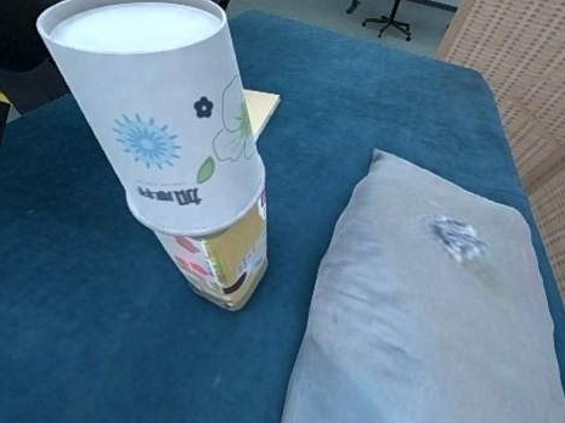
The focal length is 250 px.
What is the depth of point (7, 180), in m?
0.274
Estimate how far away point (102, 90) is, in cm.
7.1
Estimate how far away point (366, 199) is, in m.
0.257
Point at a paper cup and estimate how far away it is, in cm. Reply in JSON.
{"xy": [169, 68], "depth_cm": 7.1}
